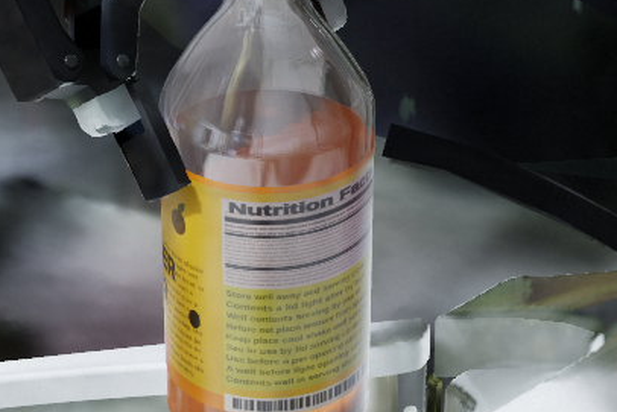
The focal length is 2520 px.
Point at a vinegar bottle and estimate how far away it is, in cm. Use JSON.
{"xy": [249, 233], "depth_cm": 80.0}
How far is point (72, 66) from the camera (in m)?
0.780
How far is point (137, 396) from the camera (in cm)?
108.3
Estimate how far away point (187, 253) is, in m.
0.817
